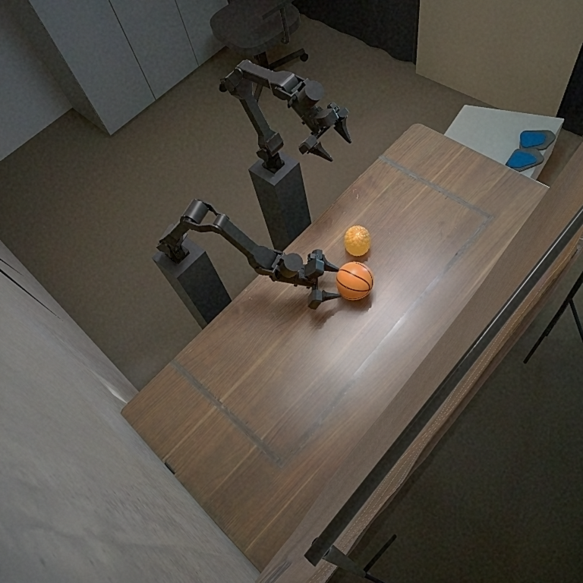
### Distance from the yellow toy fruit at (356, 242) to the orange basketball at (348, 283)? Reply in plain English.
The orange basketball at (348, 283) and the yellow toy fruit at (356, 242) sit about 0.5ft from each other.

### Length of the straight line joining pixel (329, 527) and pixel (163, 247)? Reply in plain English.
The actual distance between pixel (329, 527) and pixel (163, 247) is close to 4.3ft.

### Between pixel (329, 527) and pixel (308, 325), which is at greater depth? Reply in plain English.
Between pixel (329, 527) and pixel (308, 325), the greater distance from the camera belongs to pixel (308, 325).

### Is pixel (163, 247) more remote from the camera than pixel (168, 466)?
Yes.

### Which one is less deep in the scene, pixel (551, 446) or the yellow toy fruit at (356, 242)? Reply in plain English.
Depth-wise, of pixel (551, 446) and the yellow toy fruit at (356, 242), the nearer is the yellow toy fruit at (356, 242).

### Find the distance between the orange basketball at (348, 283) and the camera. Reply in plain English.
The camera sees the orange basketball at (348, 283) at a depth of 5.2ft.

### Tell me the distance from the camera to pixel (83, 386). Reply in plain English.
The distance between the lens and pixel (83, 386) is 4.9ft.

